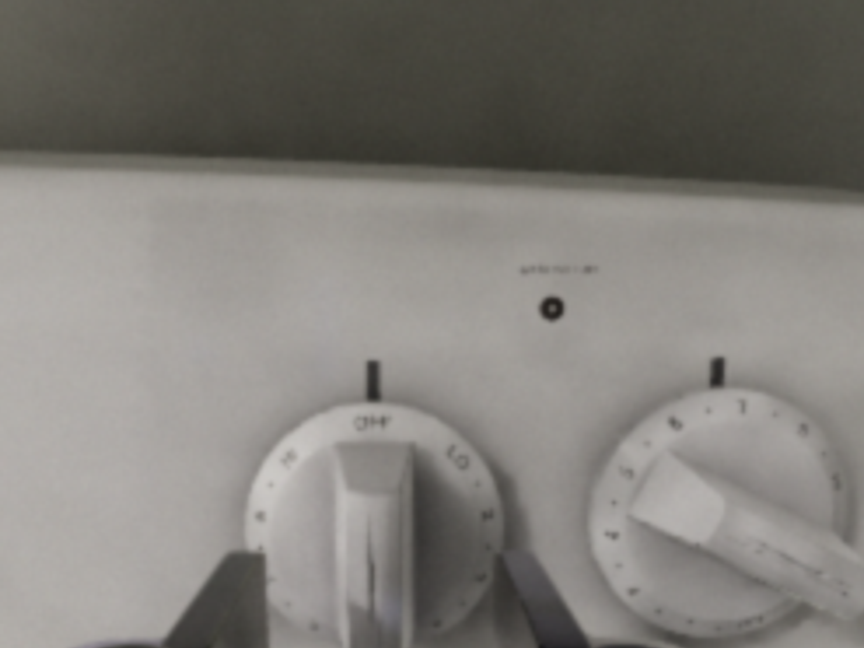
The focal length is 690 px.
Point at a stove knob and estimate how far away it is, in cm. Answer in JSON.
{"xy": [369, 551], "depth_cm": 11.4}
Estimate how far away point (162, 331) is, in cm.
14.1
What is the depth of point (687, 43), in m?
0.219
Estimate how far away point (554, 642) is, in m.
0.077
